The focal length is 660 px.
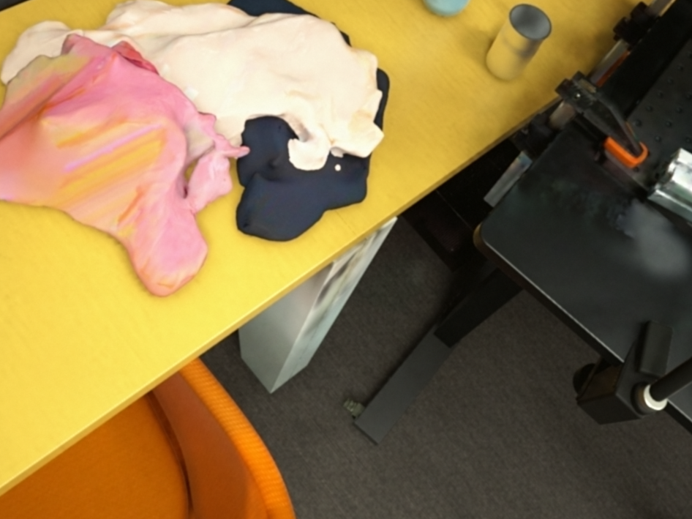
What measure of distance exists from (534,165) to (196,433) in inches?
21.70

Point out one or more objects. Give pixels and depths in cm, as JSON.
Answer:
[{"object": "dark blue clothing", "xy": [268, 193], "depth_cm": 72.0}, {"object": "metallic cup", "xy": [510, 61], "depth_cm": 85.0}, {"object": "pink shirt", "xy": [76, 108], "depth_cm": 64.3}]

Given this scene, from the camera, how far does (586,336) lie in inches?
22.75

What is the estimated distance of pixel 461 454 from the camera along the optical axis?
1.434m

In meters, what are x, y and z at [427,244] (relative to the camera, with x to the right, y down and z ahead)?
(0.202, -0.038, 1.623)

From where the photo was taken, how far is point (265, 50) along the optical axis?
2.431 ft

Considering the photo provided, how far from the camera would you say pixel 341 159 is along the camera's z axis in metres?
0.768

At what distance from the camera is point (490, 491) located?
1.413 m

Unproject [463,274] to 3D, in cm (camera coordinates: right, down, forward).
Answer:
(28.9, 3.6, 161.0)

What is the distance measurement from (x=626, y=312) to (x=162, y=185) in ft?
1.519

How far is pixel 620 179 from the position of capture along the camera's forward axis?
25.22 inches

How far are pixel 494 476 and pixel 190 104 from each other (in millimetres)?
1093

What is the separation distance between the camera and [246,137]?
72.3cm

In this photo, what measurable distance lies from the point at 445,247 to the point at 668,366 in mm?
1063

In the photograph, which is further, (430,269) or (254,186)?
(430,269)

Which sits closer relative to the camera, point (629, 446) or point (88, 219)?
point (88, 219)

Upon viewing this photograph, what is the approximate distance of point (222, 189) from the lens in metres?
0.706

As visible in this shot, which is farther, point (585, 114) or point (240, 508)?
point (240, 508)
